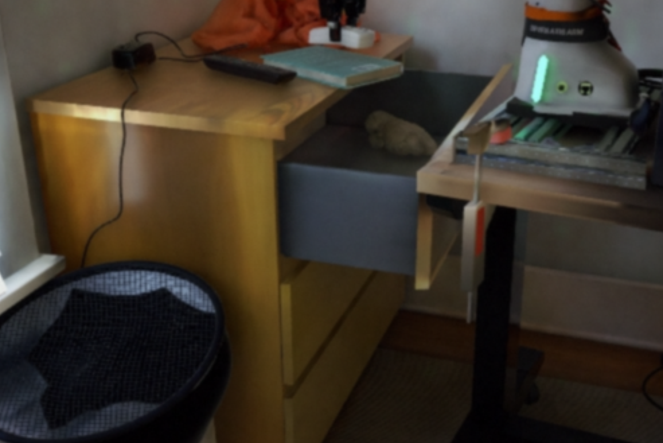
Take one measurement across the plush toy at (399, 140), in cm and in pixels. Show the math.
Actual size ≈ 7.7 cm
Opposite edges: (395, 154), (405, 121)
Size in pixels = √((405 - 395)² + (154 - 121)²) = 34 px
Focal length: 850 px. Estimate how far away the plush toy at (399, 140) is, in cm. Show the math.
Distance from the camera = focal length × actual size / size in pixels = 850 × 7.7 / 34 = 192.5 cm
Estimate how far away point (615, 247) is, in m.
2.161
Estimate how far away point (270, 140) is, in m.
1.348
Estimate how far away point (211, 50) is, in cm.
177.9
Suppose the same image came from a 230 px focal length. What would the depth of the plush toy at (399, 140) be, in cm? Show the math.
Distance from the camera = focal length × actual size / size in pixels = 230 × 7.7 / 34 = 52.1 cm
